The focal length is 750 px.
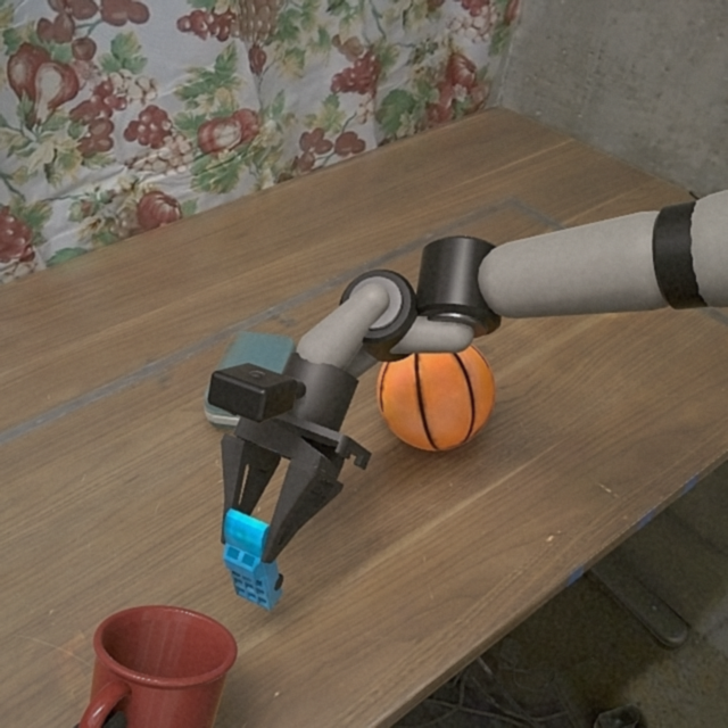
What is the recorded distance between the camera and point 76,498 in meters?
0.72

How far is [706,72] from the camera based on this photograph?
1.04 metres

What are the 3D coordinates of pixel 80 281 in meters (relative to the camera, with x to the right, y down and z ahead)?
(-0.373, -0.109, 0.986)

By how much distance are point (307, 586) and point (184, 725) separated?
197mm

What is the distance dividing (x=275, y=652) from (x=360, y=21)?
34.72 inches

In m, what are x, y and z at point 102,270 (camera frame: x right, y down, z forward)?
(-0.350, -0.126, 1.004)

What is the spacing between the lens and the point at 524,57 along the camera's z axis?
1299mm

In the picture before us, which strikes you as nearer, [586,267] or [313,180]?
[586,267]

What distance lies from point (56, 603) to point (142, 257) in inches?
20.48

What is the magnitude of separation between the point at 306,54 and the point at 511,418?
644 mm

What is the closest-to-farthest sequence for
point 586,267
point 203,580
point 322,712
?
point 586,267 < point 322,712 < point 203,580

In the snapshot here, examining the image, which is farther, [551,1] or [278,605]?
[551,1]

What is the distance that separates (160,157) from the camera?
1038mm

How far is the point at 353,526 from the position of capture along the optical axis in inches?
27.44

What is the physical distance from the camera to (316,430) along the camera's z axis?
51.6 centimetres

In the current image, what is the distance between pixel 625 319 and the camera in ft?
3.00

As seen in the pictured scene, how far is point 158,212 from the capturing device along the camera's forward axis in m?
1.08
